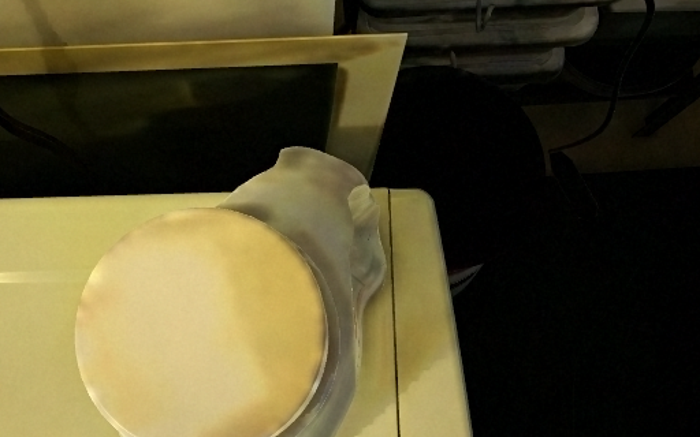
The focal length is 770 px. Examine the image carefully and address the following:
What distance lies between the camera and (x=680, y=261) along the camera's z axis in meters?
1.442

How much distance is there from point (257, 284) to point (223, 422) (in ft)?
0.109

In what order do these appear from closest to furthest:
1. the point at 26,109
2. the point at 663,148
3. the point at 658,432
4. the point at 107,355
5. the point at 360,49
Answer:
the point at 107,355
the point at 360,49
the point at 26,109
the point at 658,432
the point at 663,148

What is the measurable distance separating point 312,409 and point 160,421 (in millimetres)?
43

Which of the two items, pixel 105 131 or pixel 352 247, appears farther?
pixel 105 131

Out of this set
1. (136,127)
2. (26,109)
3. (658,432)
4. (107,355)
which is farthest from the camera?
(658,432)

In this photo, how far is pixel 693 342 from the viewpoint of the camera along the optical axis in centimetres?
140.8

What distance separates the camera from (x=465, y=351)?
138.7 centimetres

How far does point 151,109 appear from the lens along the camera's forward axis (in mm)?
568

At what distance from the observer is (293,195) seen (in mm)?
255

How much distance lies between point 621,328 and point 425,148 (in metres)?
0.660

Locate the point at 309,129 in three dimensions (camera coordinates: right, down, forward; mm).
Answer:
(-33, -72, 626)

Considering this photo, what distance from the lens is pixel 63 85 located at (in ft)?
1.703

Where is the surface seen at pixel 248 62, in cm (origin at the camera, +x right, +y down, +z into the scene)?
(-6.7, -10.2, 50.6)

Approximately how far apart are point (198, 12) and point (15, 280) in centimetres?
18.3

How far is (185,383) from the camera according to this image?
17.6 cm

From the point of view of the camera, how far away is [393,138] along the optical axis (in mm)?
968

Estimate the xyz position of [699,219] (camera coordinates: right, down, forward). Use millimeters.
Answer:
(647, 3, 1463)

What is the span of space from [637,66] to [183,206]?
1031 millimetres

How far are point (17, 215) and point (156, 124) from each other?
0.202m

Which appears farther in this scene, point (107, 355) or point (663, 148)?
point (663, 148)

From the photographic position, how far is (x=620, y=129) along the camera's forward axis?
4.933 ft

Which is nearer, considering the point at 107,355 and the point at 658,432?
the point at 107,355
